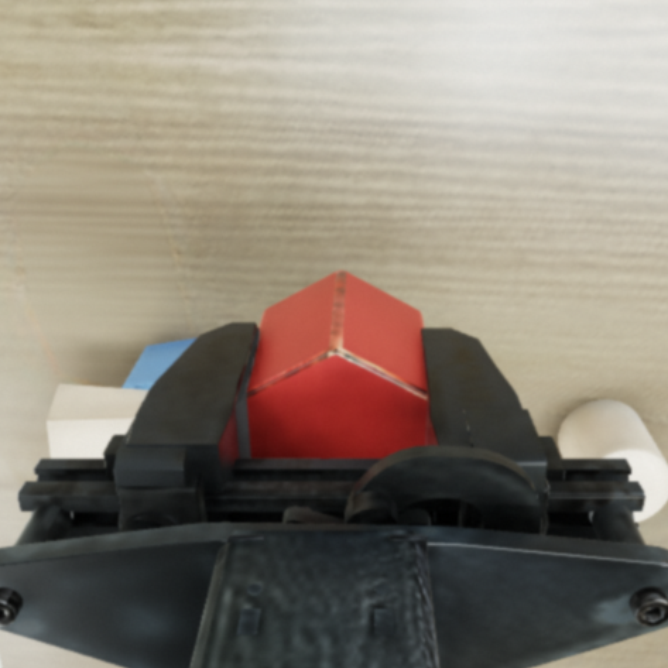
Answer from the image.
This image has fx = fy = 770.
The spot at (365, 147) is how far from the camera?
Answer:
It's about 8.9 inches away.
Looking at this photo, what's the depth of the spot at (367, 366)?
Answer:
The spot at (367, 366) sits about 5.4 inches away.
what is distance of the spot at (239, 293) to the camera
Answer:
The spot at (239, 293) sits about 9.7 inches away.
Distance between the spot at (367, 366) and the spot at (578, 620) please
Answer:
Roughly 2.1 inches.
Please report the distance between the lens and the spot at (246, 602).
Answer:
Depth: 3.7 inches.
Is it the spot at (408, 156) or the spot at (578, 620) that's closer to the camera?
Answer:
the spot at (578, 620)
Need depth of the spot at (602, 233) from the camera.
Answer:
Close to 9.2 inches.
